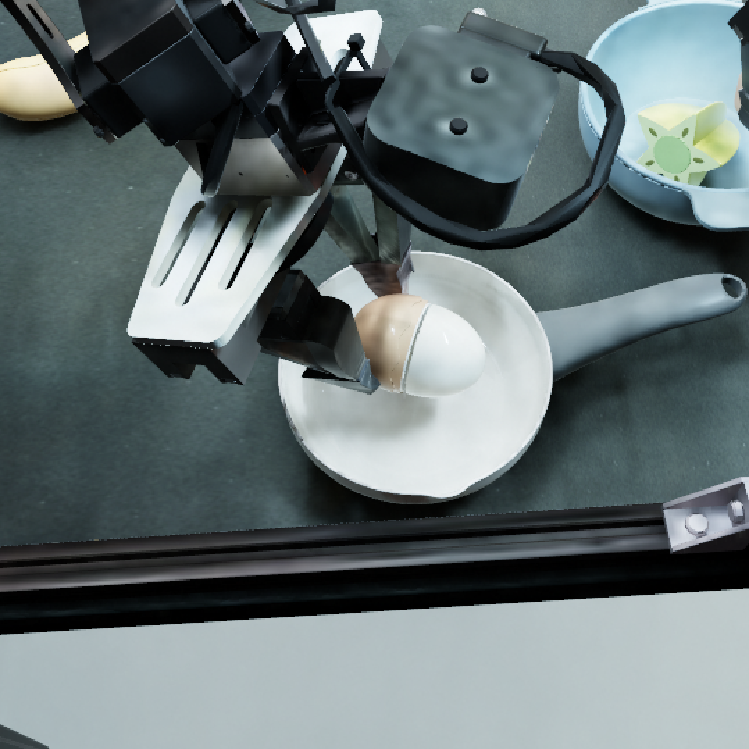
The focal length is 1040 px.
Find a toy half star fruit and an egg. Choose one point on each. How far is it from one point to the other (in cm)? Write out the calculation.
Toy half star fruit: at (682, 128), depth ~ 48.4 cm
Egg: at (432, 373), depth ~ 42.0 cm
Difference across the image ~ 16.6 cm
Depth difference = 48.4 - 42.0 = 6.4 cm
Total distance = sqrt(difference across the image**2 + depth difference**2) = sqrt(16.6**2 + 6.4**2) = 17.8 cm
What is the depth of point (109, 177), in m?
0.550
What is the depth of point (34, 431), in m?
0.480
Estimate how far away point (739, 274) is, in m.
0.491
